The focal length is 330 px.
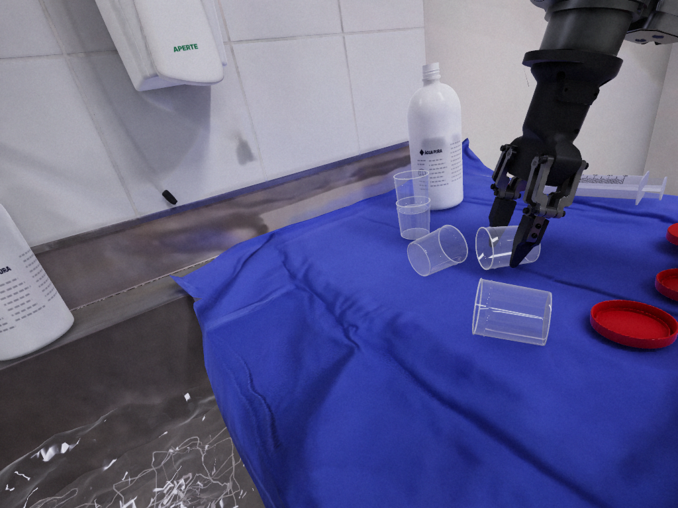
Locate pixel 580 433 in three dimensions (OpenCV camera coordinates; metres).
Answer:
(0.147, 0.109, 0.198)

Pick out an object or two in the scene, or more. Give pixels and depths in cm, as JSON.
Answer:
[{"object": "white open bottle", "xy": [439, 135], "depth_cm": 51.6}, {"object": "large clear syringe", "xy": [590, 188], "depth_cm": 46.3}]

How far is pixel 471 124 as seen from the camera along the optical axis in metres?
0.823

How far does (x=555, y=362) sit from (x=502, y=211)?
7.49 inches

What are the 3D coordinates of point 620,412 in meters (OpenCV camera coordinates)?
(0.177, 0.099, 0.204)

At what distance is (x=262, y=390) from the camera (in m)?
0.272

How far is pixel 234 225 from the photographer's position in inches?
22.13

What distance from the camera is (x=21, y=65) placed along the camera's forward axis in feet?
1.235

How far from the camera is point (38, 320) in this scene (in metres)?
0.384

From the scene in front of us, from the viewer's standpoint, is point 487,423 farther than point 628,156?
No

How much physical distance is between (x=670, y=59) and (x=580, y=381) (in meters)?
1.878

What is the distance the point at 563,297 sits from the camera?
31.4 centimetres

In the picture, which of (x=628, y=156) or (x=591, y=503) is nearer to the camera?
(x=591, y=503)

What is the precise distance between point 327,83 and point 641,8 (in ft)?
1.402

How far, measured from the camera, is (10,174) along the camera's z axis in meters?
0.395

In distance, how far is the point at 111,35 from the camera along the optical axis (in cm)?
40.3

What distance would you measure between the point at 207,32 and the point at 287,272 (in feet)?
0.989

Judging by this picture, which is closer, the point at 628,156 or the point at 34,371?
the point at 34,371
